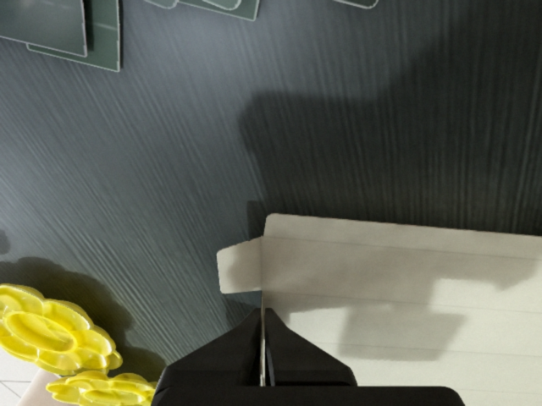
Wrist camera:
What is the distance between the camera and pixel (67,179)?
1) 33.1 cm 2) 16.7 cm
2
Is the yellow flower palette located at (48,331) more distant from the camera than 40 cm?
1) Yes 2) No
2
What's the depth to pixel (384,315)?
1) 4.2 cm 2) 17.3 cm 3) 2.0 cm 4) 8.5 cm
2
How far is pixel (506,332) from me, looking through this camera?
1) 29.7 cm 2) 17.5 cm 3) 50.4 cm 4) 10.3 cm
2
Camera distance of pixel (174,243)?
1) 18.3 cm 2) 28.1 cm 3) 43.1 cm 4) 11.9 cm
1
